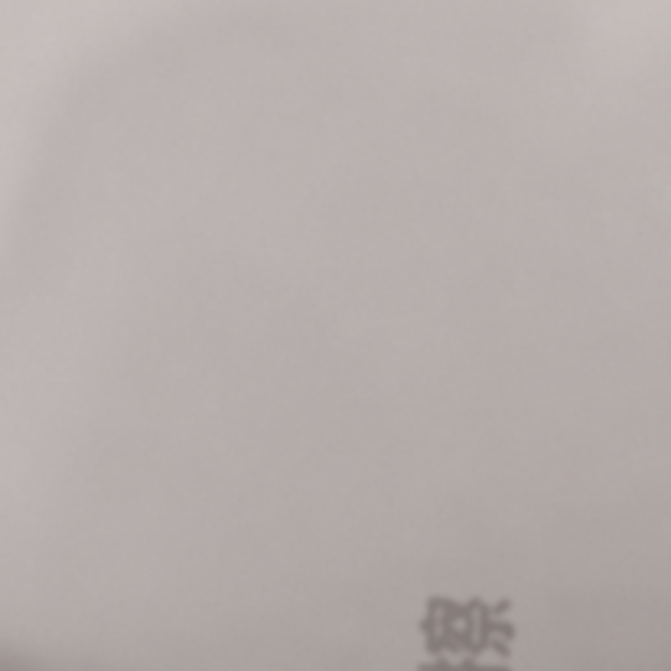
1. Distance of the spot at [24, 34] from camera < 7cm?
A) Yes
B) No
B)
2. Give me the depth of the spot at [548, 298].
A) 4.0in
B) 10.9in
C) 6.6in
A)
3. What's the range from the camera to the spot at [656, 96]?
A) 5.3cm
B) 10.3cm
B)
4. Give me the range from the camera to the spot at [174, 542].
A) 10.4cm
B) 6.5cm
A)
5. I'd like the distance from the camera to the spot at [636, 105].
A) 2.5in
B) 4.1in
B)
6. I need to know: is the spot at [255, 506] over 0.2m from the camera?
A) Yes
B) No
B)
